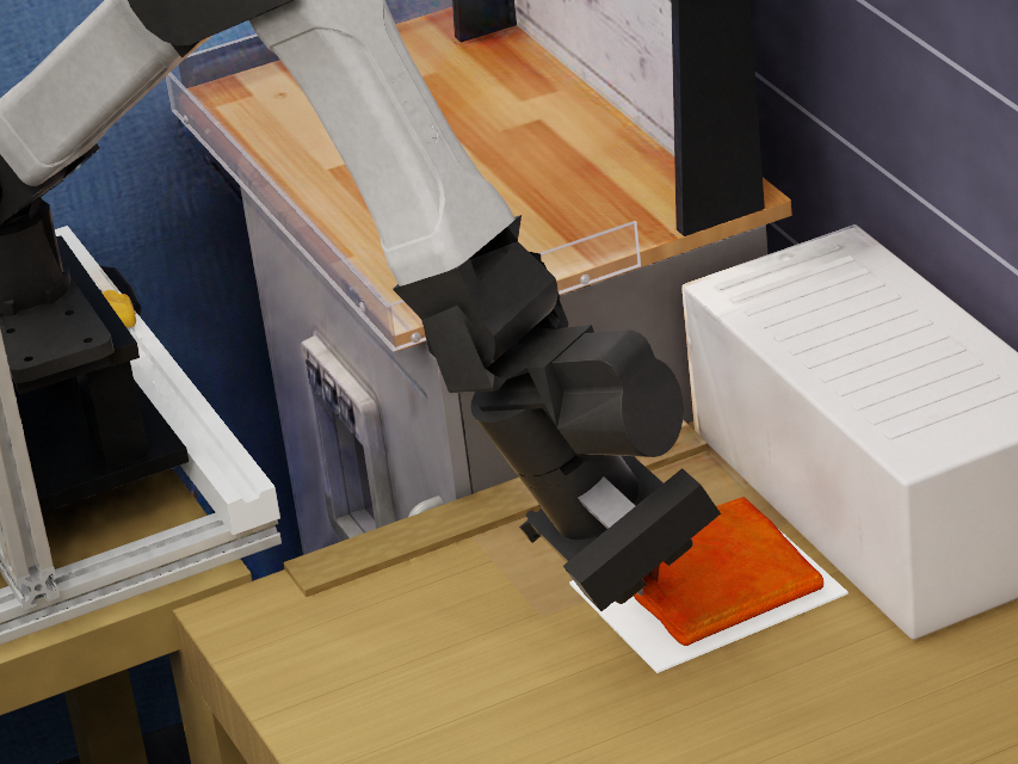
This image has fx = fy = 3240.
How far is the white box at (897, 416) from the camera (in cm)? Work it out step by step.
Real span ≈ 17.9 cm
Edges: (793, 526), (984, 326)
Span in pixels = √((984 - 793)² + (526 - 326)²) = 277 px
Distance = focal length · real span / span in pixels = 3240 · 17.9 / 277 = 209.4 cm
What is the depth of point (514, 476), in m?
2.19
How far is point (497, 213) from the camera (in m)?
1.87
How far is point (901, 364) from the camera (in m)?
2.05
